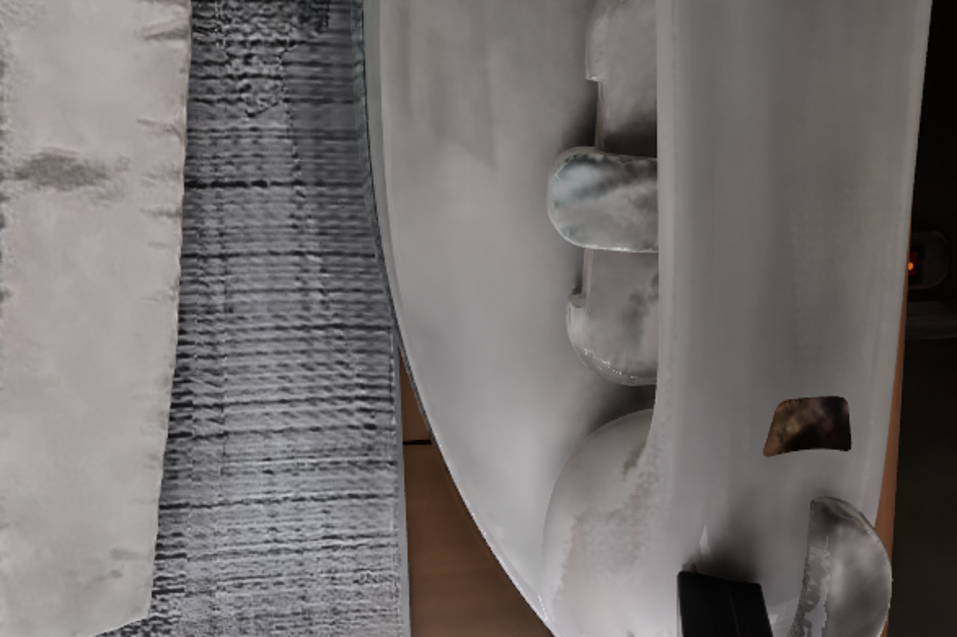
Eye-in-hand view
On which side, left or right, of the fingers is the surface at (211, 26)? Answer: I'd say left.
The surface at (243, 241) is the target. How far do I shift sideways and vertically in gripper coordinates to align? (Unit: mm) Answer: Move 98 millimetres to the left and 35 millimetres up.
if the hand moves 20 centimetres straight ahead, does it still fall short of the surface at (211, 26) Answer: no
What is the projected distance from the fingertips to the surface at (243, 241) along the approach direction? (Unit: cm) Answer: Estimated 10.4 centimetres.
